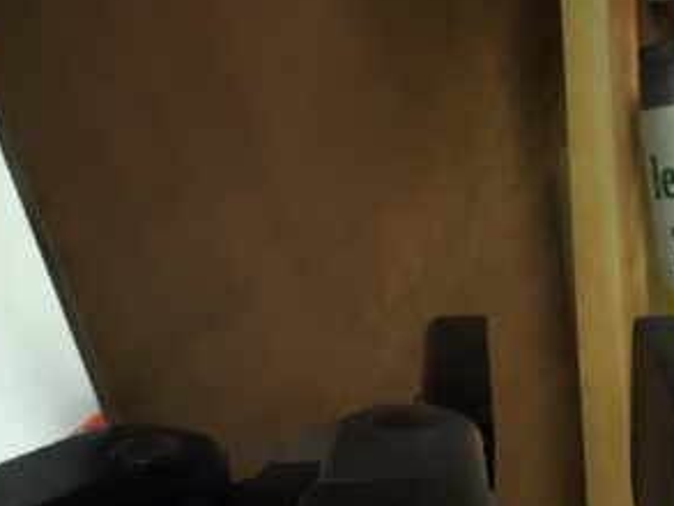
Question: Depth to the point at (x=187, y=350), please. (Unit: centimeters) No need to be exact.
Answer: Close to 15cm.

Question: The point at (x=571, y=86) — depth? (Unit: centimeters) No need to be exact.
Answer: Close to 20cm.

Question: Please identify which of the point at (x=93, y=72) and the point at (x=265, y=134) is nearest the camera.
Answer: The point at (x=93, y=72) is the nearer one.

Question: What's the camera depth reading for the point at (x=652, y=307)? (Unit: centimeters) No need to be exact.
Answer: Depth: 25cm.

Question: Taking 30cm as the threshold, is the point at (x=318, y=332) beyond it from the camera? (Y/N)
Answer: N

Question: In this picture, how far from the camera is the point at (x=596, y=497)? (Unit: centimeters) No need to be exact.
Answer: Roughly 21cm.

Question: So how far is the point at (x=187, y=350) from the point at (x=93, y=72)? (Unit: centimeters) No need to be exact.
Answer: Best guess: 3cm.

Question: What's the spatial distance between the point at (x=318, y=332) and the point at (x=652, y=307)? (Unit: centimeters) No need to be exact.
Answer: They're about 10cm apart.

